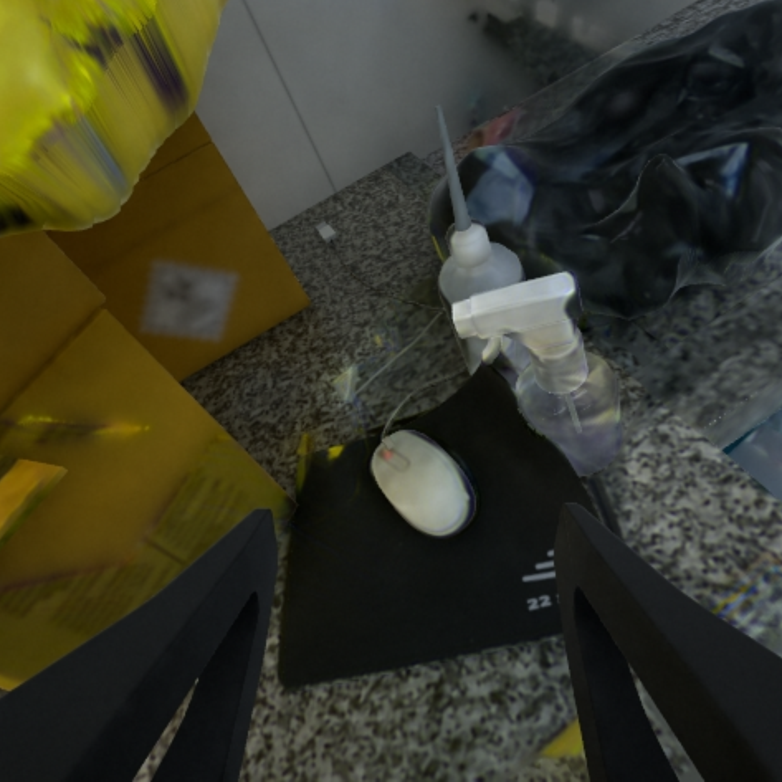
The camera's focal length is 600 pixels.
Prompt: how far away is the clear spray bottle at x=591, y=433 from the white computer mouse at x=443, y=503
[1] 2.0 inches
[2] 7.9 inches
[3] 1.0 inches
[4] 3.9 inches
Response: 4

Prompt: What's the white computer mouse at x=443, y=503's width?
[1] 2.0 inches
[2] 1.2 inches
Response: 1

Prompt: Please identify which of the clear spray bottle at x=591, y=433 and the crumpled black plastic bag at x=609, y=189 is nearest the camera.
[1] the crumpled black plastic bag
[2] the clear spray bottle
Response: 2

Prompt: What's the depth of the white computer mouse at x=443, y=503 in this frame?
[1] 25.2 inches
[2] 14.9 inches
Response: 2

